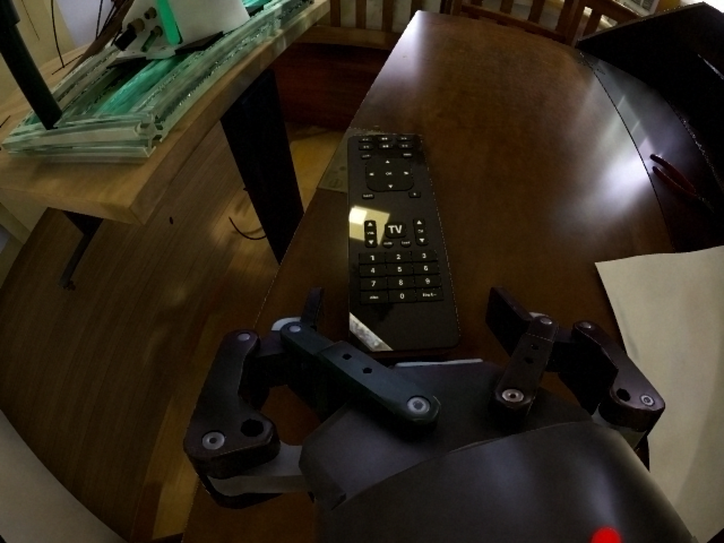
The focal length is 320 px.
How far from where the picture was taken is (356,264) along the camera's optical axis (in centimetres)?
17.1

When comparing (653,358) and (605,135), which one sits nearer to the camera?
(653,358)

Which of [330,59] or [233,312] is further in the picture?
[330,59]

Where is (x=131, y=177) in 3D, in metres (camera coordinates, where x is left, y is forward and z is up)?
(0.216, 0.237, 0.089)

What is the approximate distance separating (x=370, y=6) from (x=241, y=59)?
0.91 meters

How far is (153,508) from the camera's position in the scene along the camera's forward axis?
0.68 m

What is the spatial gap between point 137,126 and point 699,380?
0.53 m

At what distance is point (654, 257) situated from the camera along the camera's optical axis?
0.19 m

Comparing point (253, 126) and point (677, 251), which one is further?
point (253, 126)

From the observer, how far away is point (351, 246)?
177 millimetres

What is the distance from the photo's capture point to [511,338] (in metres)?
0.13

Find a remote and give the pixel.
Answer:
(402,276)

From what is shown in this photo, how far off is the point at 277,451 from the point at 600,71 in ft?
2.19

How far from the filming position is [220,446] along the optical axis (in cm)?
6.2

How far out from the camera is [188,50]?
0.950ft

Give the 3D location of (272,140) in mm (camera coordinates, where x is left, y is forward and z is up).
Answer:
(158, 514, 229)

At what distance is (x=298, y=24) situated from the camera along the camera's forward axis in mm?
420

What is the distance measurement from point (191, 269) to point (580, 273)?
1.21 meters
